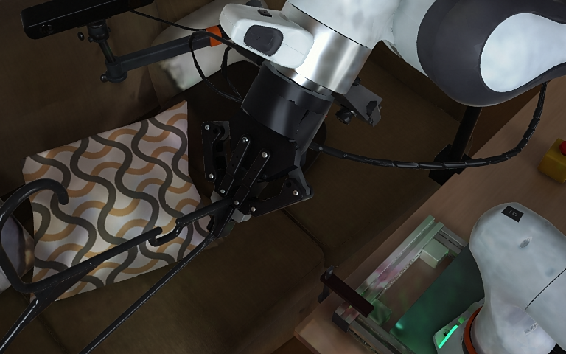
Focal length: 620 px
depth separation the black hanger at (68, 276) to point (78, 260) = 0.97 meters
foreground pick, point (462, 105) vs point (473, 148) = point (462, 105)
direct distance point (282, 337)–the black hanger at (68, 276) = 1.49 meters
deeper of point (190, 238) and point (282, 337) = point (282, 337)
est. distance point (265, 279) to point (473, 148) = 1.25 meters
